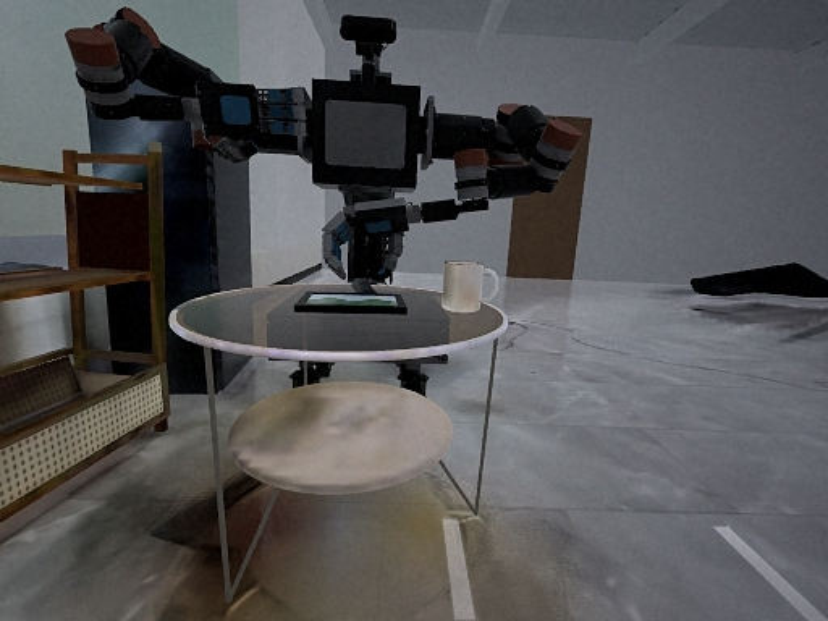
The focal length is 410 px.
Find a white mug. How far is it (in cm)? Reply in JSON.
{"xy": [456, 283], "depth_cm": 78.3}
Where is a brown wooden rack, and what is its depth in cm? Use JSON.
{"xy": [70, 432], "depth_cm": 86.3}
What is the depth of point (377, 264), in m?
1.534
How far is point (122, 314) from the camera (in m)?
1.363
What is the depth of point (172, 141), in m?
1.273
